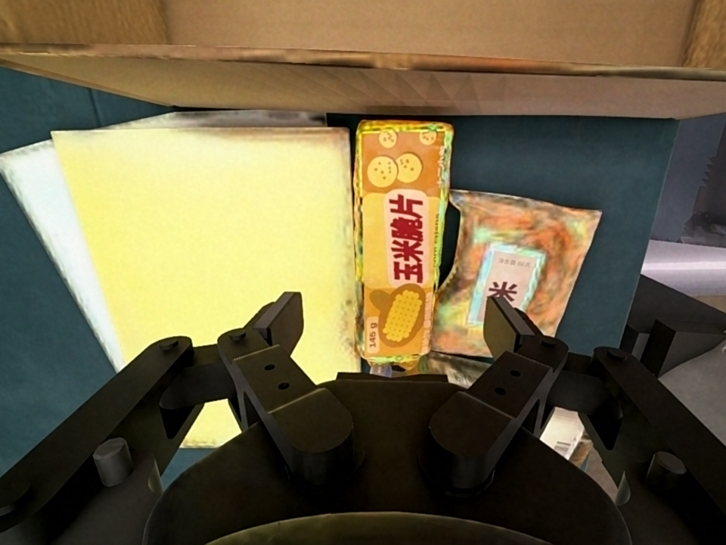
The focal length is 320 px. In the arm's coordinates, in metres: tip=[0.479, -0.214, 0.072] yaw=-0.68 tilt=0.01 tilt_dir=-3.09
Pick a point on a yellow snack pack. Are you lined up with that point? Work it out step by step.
Yellow snack pack: at (393, 237)
Where the gripper would land: (395, 265)
Offset right in the picture ≈ -0.002 m
Offset up in the picture ≈ 0.020 m
Picture right, in the arm's axes = (cos(yaw), sin(yaw)) = (cos(-0.68), sin(-0.68)) = (0.778, -0.629)
Picture up, in the arm's axes = (-sin(yaw), cos(yaw)) = (0.629, 0.778)
Move = offset right × picture right + offset up × picture up = -0.002 × (0.778, -0.629) + 0.020 × (0.629, 0.778) = (0.011, 0.017) m
Target = tip + move = (0.479, -0.214) + (0.011, 0.017) = (0.490, -0.197) m
Distance to move = √(0.011² + 0.017²) = 0.02025 m
Lined up (within 0.02 m)? 0.02025 ≥ 0.02, so no
